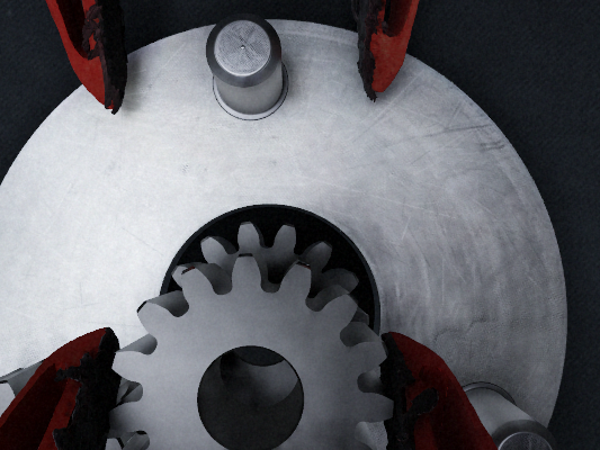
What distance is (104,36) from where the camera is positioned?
11.7cm

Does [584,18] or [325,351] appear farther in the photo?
[584,18]

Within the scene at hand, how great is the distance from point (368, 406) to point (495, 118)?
0.291 ft

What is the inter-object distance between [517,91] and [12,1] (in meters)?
0.126

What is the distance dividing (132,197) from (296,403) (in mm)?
65

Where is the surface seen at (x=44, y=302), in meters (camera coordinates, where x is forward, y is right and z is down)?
(0.136, -0.058, 0.018)

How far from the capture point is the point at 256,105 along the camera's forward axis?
130 millimetres

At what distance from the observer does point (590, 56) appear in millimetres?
149

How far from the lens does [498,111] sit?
0.485ft

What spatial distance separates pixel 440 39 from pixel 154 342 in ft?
0.331

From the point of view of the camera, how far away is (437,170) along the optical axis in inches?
5.47

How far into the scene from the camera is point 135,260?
137 millimetres

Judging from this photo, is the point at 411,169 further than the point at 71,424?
Yes

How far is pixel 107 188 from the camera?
13.7 cm

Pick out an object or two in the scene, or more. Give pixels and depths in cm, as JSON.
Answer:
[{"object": "silver planetary gear", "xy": [328, 376], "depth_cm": 8.7}]

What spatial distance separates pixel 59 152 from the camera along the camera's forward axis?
0.449ft

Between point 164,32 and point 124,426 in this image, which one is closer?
point 124,426

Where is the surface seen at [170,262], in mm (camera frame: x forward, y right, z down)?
(137, -30, 9)
